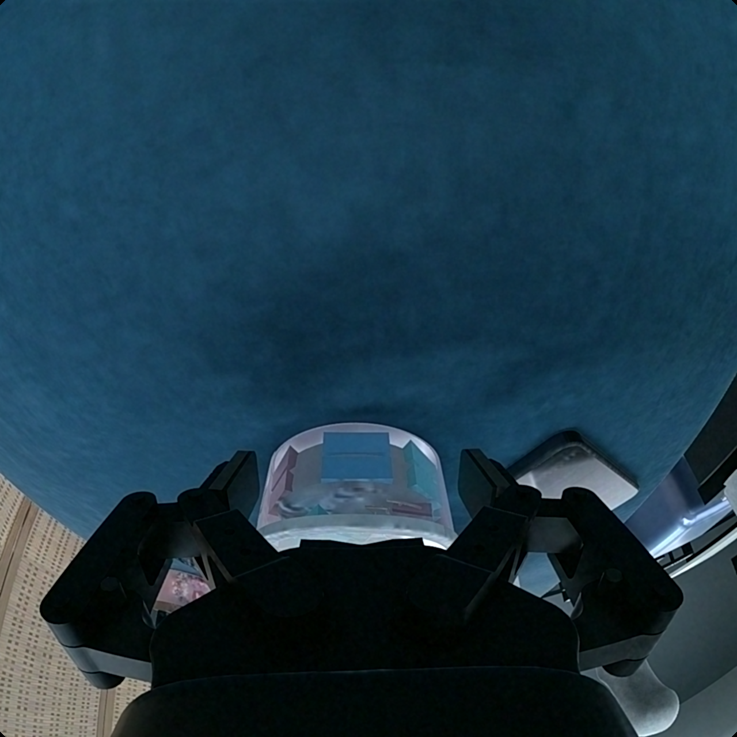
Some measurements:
- front-most of pixel (357, 722), pixel (231, 591): pixel (357, 722)
- pixel (365, 592) camera range (centimetres): 6.3
- camera depth of pixel (514, 728) (centimetres): 1.6
- further back: pixel (568, 478) or pixel (175, 597): pixel (175, 597)
- camera-to-pixel (130, 507) distance (centimetres): 8.3
